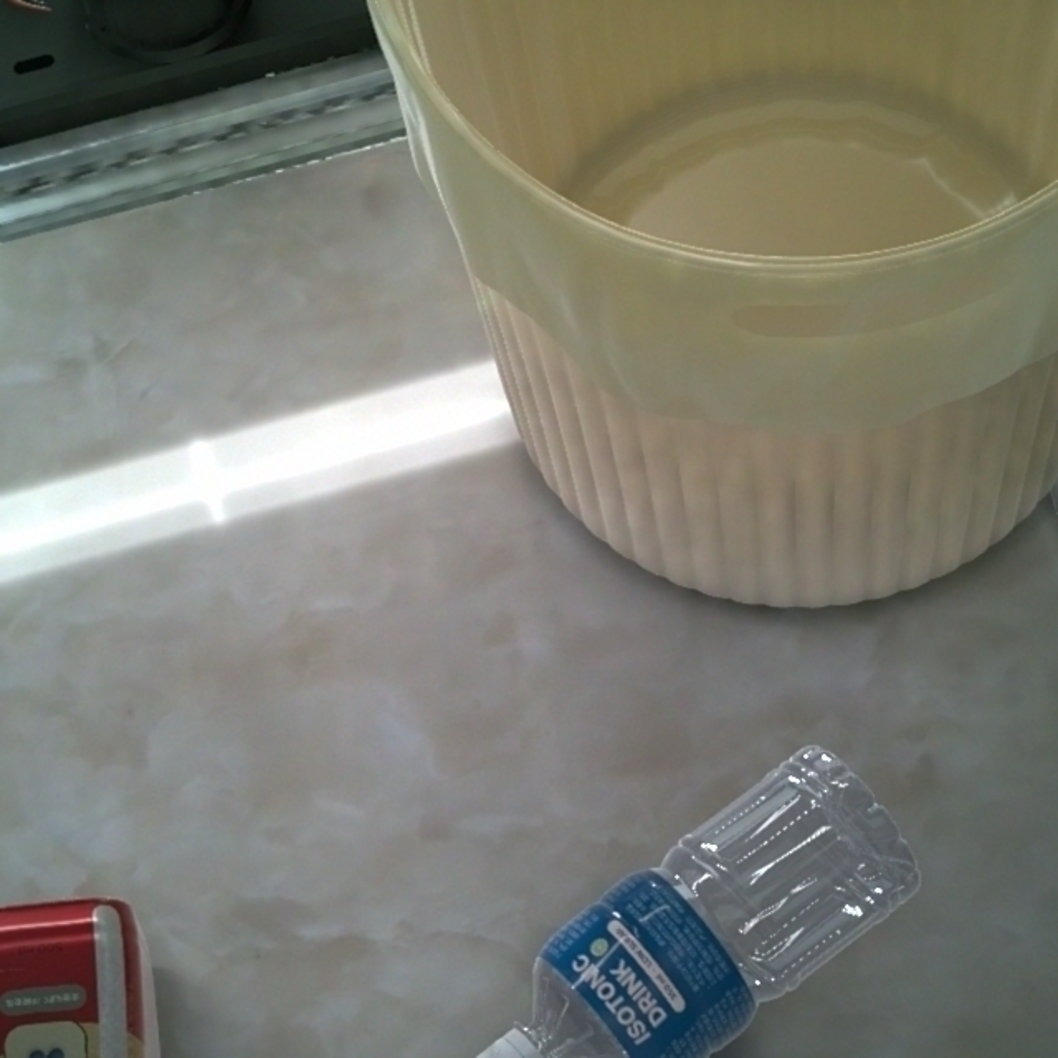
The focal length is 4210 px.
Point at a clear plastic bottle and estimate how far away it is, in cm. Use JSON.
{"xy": [779, 900], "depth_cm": 138.9}
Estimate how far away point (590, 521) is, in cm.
149.3
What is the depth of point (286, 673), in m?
1.498
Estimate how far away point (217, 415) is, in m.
1.541
